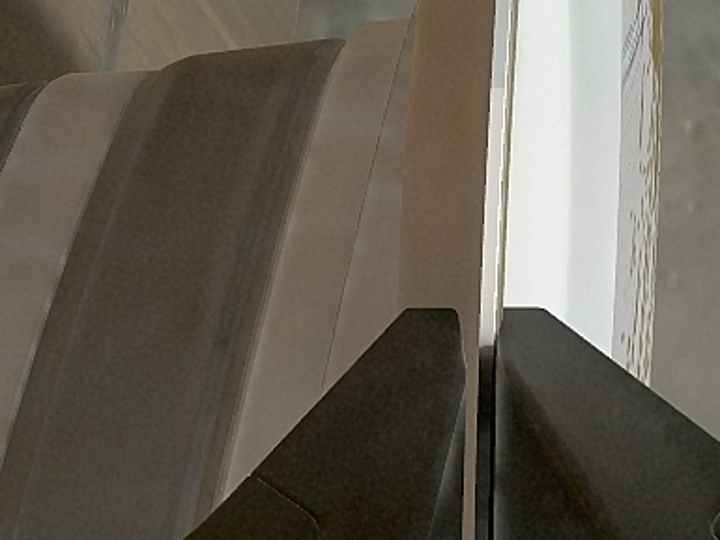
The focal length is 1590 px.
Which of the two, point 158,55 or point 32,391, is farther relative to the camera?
point 158,55

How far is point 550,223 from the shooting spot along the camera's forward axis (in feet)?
0.95

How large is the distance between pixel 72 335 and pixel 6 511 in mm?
40

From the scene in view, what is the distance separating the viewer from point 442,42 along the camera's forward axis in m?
0.15

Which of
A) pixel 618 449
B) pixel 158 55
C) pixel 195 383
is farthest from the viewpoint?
pixel 158 55

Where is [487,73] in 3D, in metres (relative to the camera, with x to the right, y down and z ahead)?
(0.011, -0.016, 0.133)

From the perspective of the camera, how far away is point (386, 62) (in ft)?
1.17

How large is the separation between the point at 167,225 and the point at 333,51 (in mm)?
62

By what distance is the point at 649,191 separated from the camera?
35.2cm

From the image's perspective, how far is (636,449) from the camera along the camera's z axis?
0.302ft

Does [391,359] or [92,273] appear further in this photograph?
[92,273]

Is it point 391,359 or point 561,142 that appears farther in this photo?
point 561,142

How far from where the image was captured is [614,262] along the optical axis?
0.34 m

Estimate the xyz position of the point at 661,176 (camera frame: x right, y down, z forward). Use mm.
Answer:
(154, -48, 811)

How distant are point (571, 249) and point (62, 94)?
143 millimetres

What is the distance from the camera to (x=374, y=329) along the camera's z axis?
300mm

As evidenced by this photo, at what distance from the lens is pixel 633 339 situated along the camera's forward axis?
34.5cm

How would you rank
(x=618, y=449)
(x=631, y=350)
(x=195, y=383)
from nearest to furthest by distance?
1. (x=618, y=449)
2. (x=195, y=383)
3. (x=631, y=350)

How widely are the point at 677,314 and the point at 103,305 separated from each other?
49.5 centimetres

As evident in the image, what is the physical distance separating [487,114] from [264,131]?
0.23 metres

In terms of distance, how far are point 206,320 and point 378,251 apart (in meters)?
0.04

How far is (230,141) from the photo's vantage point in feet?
1.18

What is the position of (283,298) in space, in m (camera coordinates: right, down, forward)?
(-0.016, 0.006, 0.323)
